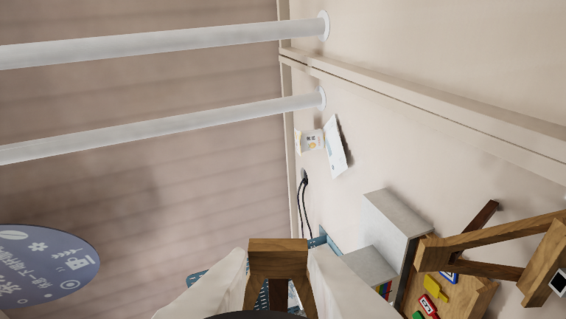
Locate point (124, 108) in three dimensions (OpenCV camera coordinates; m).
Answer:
(-0.396, -0.128, 0.667)

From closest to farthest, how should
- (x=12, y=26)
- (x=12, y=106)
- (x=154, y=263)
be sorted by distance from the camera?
(x=12, y=26) → (x=12, y=106) → (x=154, y=263)

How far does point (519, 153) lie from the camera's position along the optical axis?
0.222 metres

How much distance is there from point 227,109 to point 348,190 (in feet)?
1.016

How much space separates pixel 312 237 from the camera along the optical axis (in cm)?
89.9

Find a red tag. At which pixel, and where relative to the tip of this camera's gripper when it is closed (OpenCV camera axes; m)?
(428, 306), offset (0.219, 0.164, 0.247)

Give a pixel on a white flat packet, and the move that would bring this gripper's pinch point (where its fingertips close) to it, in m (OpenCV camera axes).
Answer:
(340, 165), offset (0.122, -0.043, 0.401)

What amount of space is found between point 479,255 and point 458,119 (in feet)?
0.546

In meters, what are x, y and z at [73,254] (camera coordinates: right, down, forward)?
(-0.530, 0.239, 0.672)

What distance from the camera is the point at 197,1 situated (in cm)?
61.7

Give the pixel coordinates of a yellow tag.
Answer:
(430, 280)

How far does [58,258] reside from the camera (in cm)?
66.2

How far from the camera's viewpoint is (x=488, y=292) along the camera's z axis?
0.290 meters

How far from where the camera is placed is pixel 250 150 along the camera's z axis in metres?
0.841

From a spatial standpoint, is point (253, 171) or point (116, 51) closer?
point (116, 51)

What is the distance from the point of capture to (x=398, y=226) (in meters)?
0.373

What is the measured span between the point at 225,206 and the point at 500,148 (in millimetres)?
793

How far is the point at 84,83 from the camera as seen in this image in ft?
2.021

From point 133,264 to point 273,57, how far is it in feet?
2.641

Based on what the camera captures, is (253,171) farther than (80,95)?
Yes
